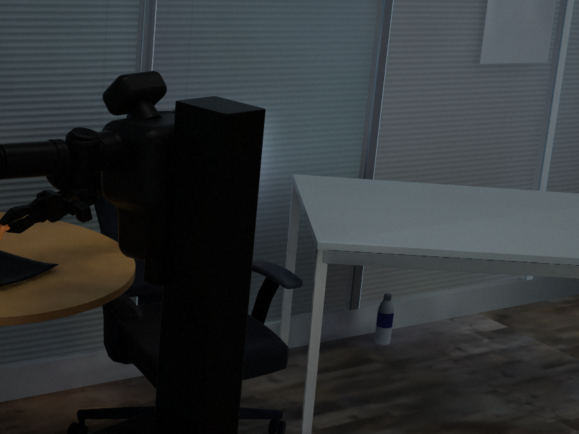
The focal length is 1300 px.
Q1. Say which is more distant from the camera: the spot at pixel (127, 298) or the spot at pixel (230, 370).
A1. spot at pixel (127, 298)

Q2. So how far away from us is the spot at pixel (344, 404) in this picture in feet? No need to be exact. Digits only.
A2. 16

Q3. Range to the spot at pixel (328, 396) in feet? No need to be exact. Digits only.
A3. 16

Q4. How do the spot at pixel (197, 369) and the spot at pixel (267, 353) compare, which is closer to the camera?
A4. spot at pixel (197, 369)

